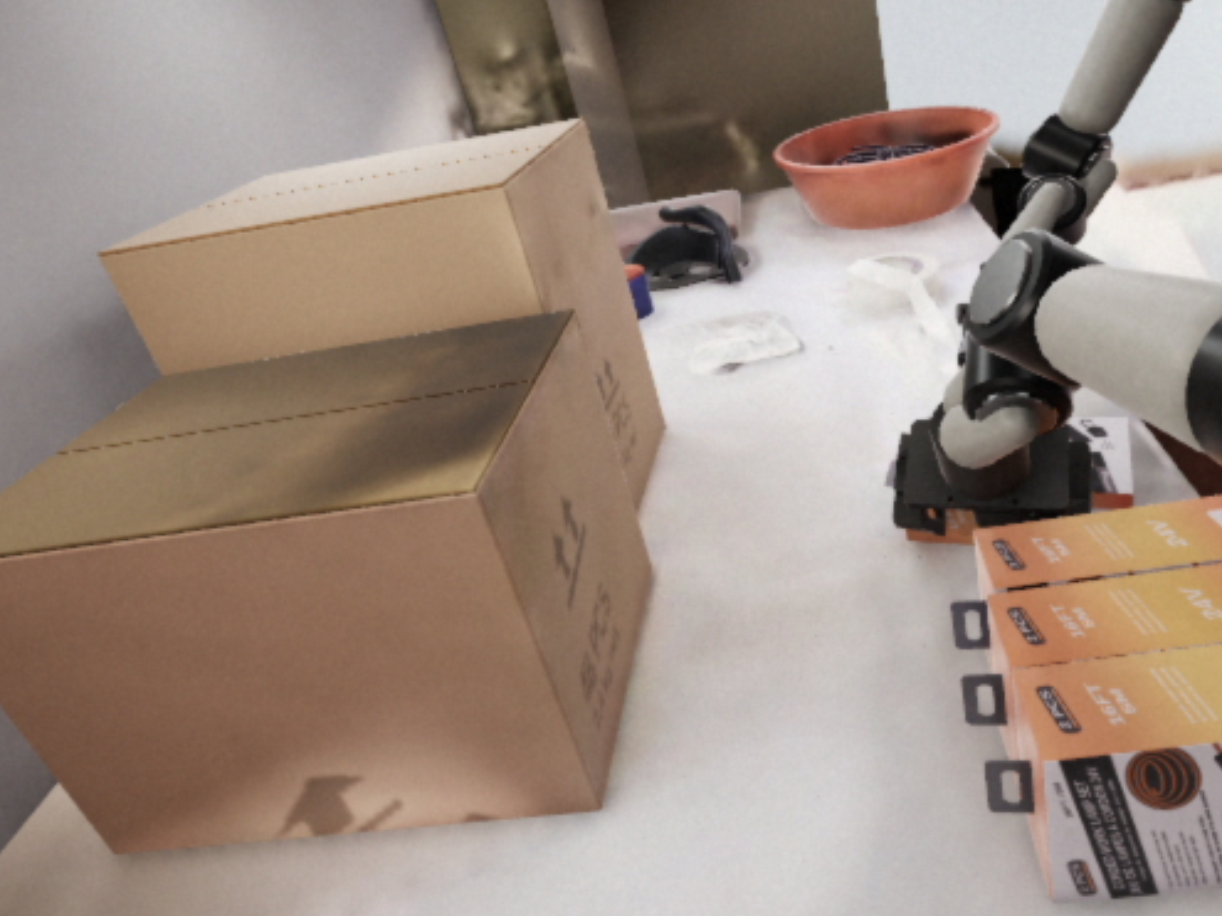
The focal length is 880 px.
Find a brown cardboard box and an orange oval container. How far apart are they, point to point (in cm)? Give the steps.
Brown cardboard box: at (317, 591), depth: about 45.9 cm
Orange oval container: at (919, 174), depth: about 129.8 cm
Difference across the image: about 62.3 cm
Depth difference = 129.8 - 45.9 = 83.9 cm
Distance = sqrt(difference across the image^2 + depth difference^2) = sqrt(62.3^2 + 83.9^2) = 104.5 cm
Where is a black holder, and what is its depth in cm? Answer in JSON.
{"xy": [714, 243], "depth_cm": 134.3}
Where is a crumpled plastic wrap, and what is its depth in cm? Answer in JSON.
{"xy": [731, 344], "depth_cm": 104.7}
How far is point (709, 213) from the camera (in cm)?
131.4
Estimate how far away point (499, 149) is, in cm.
72.8
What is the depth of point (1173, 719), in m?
0.393
